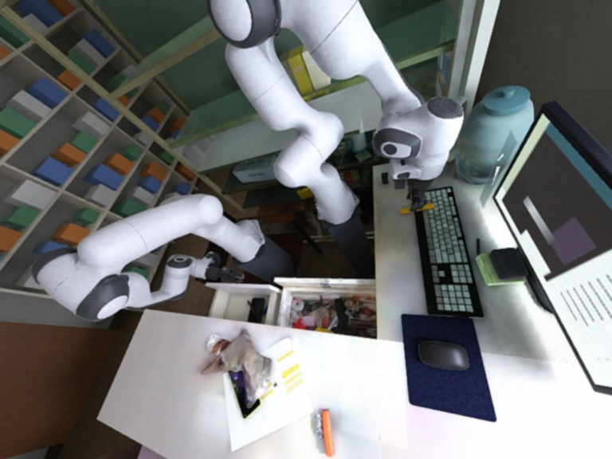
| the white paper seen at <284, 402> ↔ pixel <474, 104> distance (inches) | 95.8 |
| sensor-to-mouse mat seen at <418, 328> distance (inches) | 23.6 |
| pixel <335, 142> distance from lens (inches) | 24.1 |
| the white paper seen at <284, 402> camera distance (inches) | 25.4 |
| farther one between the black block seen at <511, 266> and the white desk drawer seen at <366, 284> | white desk drawer |
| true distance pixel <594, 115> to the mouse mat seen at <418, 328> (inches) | 42.6 |
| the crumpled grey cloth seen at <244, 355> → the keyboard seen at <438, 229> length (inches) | 30.9 |
